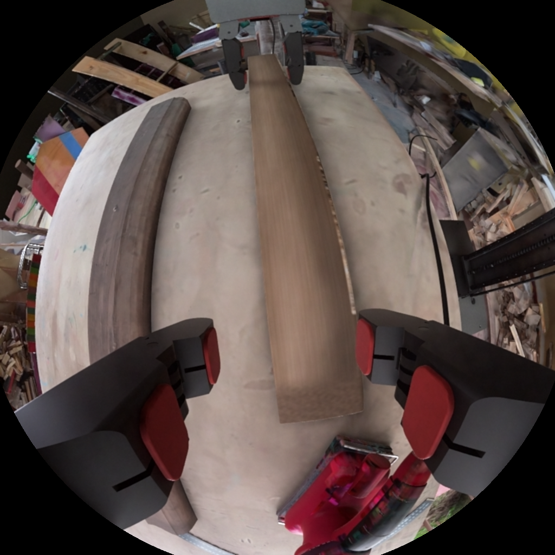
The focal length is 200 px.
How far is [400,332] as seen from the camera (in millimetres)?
95

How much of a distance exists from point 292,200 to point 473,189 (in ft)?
4.946

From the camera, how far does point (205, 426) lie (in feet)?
0.690

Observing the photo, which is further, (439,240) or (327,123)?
(327,123)

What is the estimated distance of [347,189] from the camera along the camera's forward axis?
0.267m

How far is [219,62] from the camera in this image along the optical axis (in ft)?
2.310

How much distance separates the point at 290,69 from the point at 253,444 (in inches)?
26.80

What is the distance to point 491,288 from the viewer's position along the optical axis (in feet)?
2.627

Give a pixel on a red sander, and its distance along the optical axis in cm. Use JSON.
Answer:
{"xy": [361, 490], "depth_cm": 11.9}

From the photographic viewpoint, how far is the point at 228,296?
246 mm

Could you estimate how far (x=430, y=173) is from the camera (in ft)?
3.849

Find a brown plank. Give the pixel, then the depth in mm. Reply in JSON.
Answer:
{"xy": [284, 146], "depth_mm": 261}

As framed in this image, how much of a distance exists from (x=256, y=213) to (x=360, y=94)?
1.437 ft

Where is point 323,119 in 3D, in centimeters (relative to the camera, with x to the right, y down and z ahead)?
(8.9, -30.8, 30.7)

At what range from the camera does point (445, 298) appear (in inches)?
6.47

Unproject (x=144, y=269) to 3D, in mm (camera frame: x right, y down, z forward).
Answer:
(-185, -11, 244)

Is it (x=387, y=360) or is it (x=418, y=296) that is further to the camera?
(x=418, y=296)

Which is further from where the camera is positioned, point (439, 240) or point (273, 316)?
point (439, 240)

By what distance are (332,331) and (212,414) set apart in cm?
18.6
